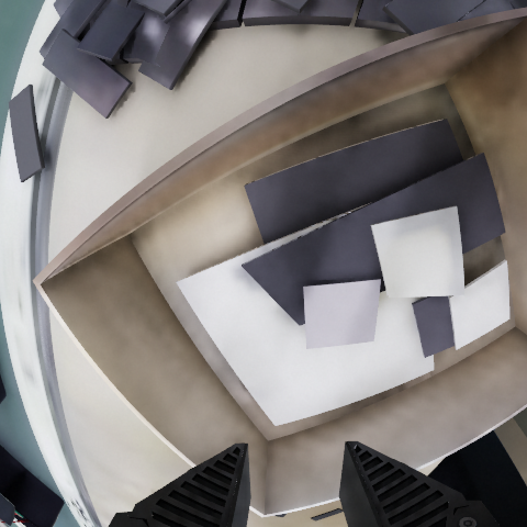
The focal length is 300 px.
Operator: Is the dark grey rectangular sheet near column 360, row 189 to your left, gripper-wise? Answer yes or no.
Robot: No.
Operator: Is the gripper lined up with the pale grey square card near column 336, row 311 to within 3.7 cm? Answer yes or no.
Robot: No.
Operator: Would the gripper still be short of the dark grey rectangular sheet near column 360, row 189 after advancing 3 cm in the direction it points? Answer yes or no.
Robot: Yes.
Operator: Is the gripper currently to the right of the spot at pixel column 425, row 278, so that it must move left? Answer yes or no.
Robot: No.
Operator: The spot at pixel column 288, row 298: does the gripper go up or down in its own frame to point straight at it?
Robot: It's up in the gripper's frame.
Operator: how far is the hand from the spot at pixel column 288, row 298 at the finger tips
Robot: Around 8.1 cm to the spot at pixel column 288, row 298.
